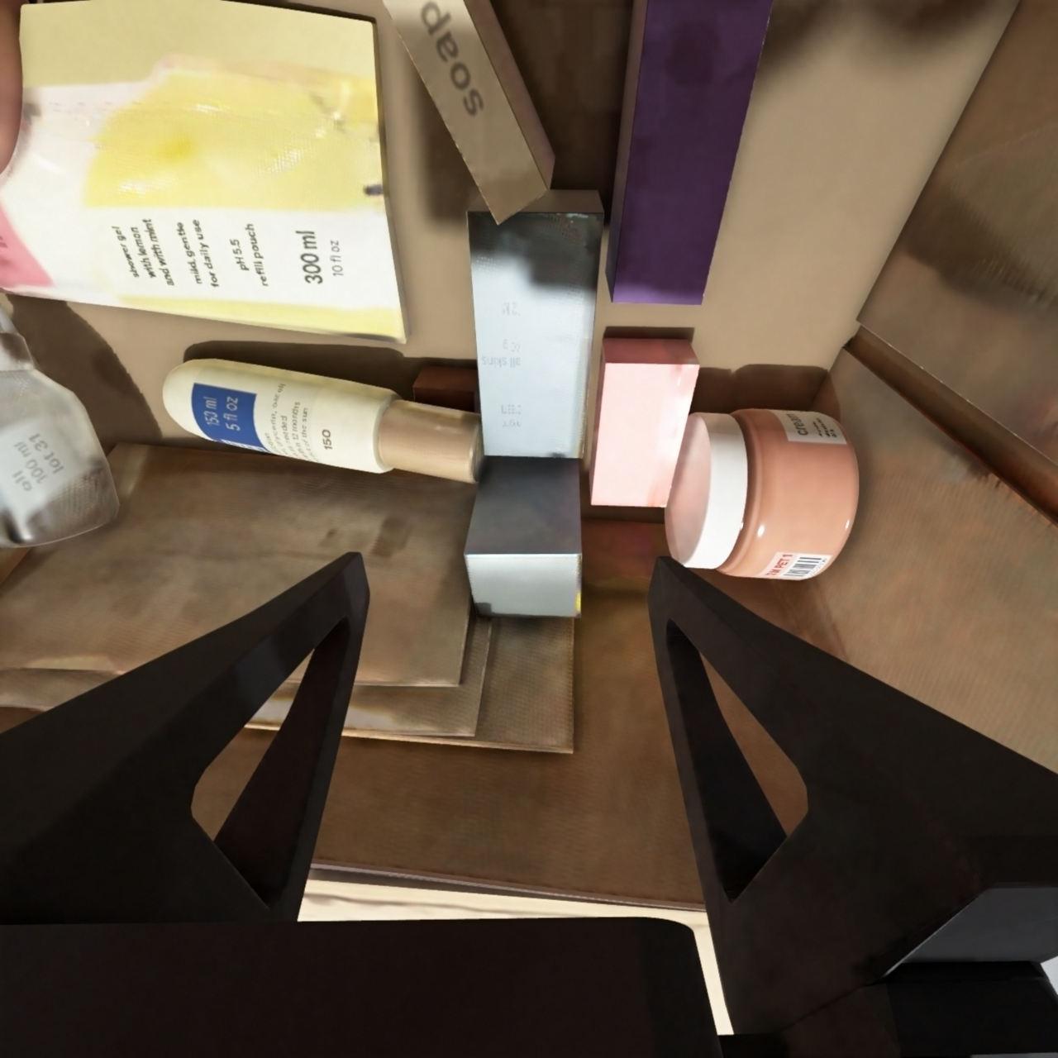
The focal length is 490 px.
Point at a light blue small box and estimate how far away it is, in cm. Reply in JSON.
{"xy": [555, 269], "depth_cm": 19.2}
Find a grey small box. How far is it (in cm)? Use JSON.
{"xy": [540, 582], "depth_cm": 22.8}
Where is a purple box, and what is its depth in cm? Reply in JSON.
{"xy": [658, 215], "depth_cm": 18.4}
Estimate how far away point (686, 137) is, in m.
0.168
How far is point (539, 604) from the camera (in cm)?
23.9
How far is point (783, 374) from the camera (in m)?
0.270
